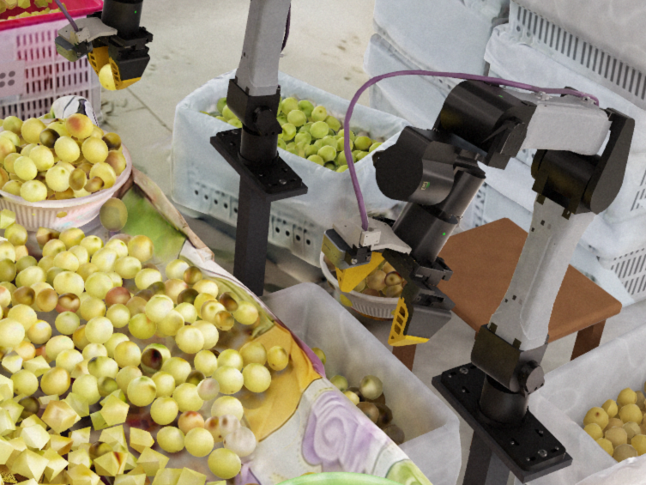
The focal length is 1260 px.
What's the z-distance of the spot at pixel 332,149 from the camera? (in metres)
2.52
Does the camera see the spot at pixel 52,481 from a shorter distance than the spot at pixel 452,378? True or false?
true
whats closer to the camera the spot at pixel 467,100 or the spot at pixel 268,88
spot at pixel 467,100
